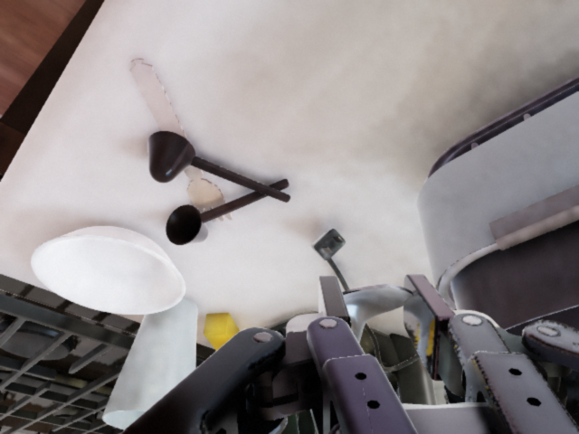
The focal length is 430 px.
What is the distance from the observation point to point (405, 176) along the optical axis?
0.333 m

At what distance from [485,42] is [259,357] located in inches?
9.08

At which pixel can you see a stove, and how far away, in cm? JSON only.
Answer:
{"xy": [106, 340], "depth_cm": 51.0}

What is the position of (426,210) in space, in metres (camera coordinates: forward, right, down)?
(0.250, 0.080, -0.004)

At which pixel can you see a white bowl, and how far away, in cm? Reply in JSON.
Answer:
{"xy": [78, 265], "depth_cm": 42.4}

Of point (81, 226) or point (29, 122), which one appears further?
point (29, 122)

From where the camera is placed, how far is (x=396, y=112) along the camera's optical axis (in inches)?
11.30

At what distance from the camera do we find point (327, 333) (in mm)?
114

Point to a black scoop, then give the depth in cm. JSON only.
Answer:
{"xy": [162, 149], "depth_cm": 29.7}

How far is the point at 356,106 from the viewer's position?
0.284 meters

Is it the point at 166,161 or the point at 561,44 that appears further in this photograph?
the point at 166,161

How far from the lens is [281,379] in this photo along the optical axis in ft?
0.356

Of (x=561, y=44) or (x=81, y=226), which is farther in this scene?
(x=81, y=226)

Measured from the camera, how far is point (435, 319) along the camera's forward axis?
5.04 inches

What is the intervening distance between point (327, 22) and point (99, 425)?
0.850m

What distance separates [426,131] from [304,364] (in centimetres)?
23.1

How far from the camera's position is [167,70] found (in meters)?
0.268

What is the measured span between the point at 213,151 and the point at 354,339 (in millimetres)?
234

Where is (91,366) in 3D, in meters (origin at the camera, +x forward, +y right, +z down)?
(0.755, -0.348, 0.263)

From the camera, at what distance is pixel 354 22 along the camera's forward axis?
0.241 metres

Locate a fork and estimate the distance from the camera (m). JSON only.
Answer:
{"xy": [149, 79], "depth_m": 0.270}
